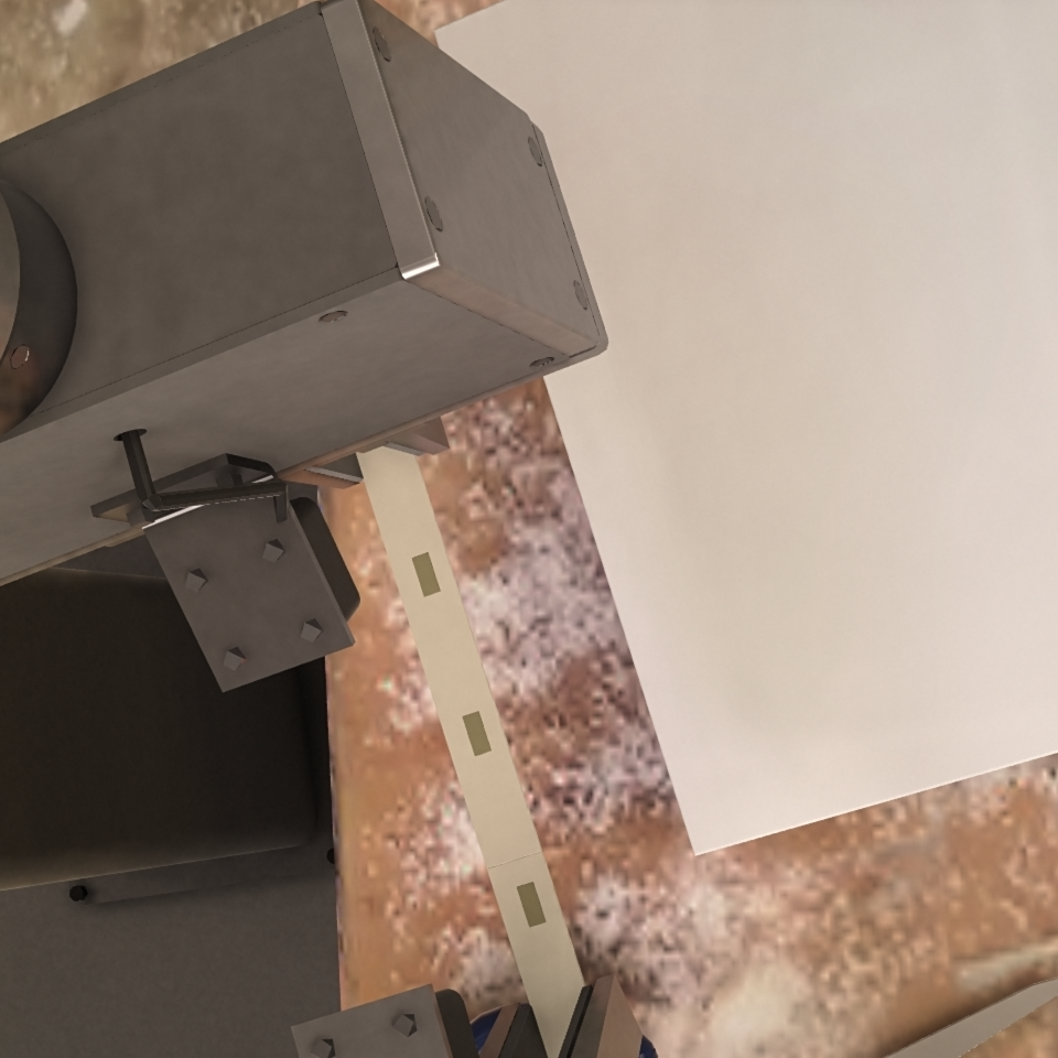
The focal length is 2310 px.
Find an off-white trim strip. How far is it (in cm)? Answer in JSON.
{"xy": [447, 671], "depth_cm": 49.8}
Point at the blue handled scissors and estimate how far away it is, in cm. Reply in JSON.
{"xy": [953, 1047], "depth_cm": 55.2}
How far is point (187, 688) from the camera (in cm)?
127.8
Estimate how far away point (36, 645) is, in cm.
113.7
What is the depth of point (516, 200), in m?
0.38
